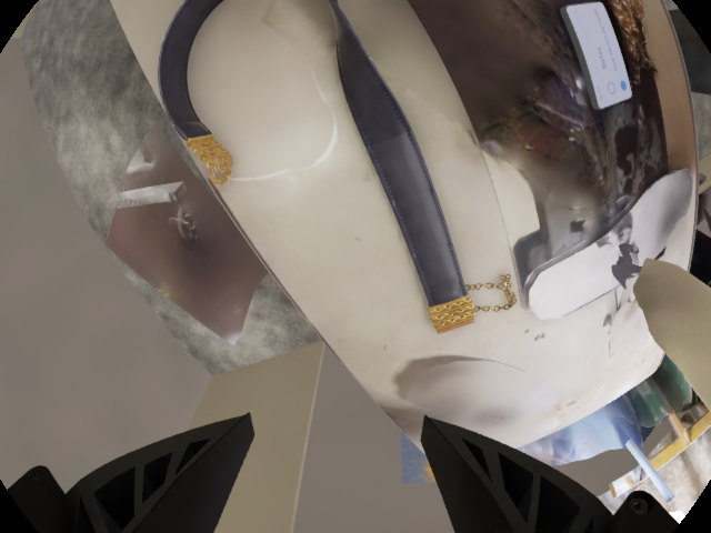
**Question:** What's the range from the camera to the spot at pixel <619, 404>, in cm?
**Answer:** Approximately 35.1 cm

**Question:** What's the range from the camera to the mobile phone at <601, 83>, in cm?
**Answer:** Approximately 12.5 cm

**Question:** What's the range from the camera to the white insole at <563, 287>, in cm?
**Answer:** Approximately 21.6 cm

